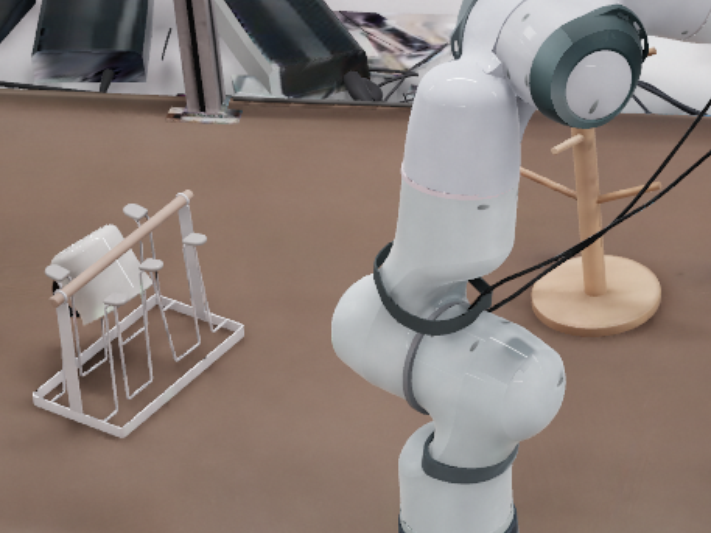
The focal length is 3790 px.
- Find the distance between the white wire dish rack at (63, 313) and the camera. I need it in cm. Just the number.
= 413
- Depth to the wooden cup rack at (599, 303), please. I need it in cm. Just the number.
= 429
- For the log: distance between the white wire dish rack at (63, 313) and the wooden cup rack at (599, 303), in cm? Just the number.
= 62
- What's the depth to pixel (475, 519), in cm? Just the number.
= 368
- How much distance separates the camera from pixel (56, 271), in cm? Just the number.
= 418
